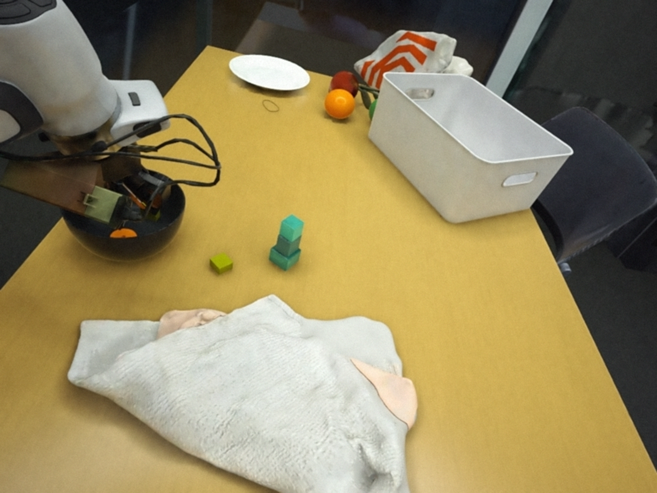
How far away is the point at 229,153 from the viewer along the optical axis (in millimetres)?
903

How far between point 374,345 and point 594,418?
0.343 m

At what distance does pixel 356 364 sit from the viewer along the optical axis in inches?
22.10

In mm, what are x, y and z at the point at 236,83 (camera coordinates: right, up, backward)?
(-251, 443, -1151)

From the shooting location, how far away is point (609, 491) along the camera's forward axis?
0.545 metres

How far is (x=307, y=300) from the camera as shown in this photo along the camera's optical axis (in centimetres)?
66.0

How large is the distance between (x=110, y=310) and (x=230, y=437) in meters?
0.250

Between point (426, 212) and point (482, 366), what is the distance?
370mm

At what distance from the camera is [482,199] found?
2.866 feet

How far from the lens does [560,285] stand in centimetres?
83.1

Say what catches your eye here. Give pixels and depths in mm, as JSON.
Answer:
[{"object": "yellow-green block", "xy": [222, 262], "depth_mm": 657}, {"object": "orange fruit", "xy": [335, 101], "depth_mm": 1085}, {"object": "grey-teal block", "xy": [284, 248], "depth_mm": 670}, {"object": "white plate", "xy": [280, 76], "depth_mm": 1248}, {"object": "white towel", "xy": [296, 405], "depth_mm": 496}, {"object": "white plastic bin", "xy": [502, 149], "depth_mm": 1064}]

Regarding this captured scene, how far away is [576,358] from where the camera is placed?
2.296 feet

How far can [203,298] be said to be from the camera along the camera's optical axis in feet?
2.033

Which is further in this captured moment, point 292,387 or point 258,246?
point 258,246

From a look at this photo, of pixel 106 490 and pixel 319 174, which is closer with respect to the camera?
pixel 106 490

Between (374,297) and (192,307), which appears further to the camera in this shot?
(374,297)

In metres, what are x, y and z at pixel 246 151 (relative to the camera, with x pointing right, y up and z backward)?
(-0.180, 0.207, -0.922)

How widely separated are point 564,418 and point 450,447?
19.8cm
